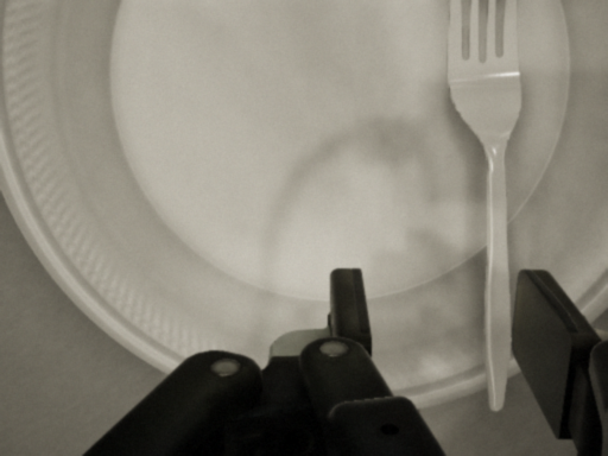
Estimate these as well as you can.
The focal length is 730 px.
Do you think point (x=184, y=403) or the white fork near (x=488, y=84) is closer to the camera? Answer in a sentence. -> Comparing point (x=184, y=403) and the white fork near (x=488, y=84), the smaller distance from the camera belongs to point (x=184, y=403).
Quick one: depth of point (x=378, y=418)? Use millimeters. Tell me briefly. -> Measured from the camera, point (x=378, y=418) is 100 mm away.
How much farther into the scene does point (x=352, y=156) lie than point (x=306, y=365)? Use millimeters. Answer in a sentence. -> From the camera, point (x=352, y=156) is more distant than point (x=306, y=365) by 131 mm.
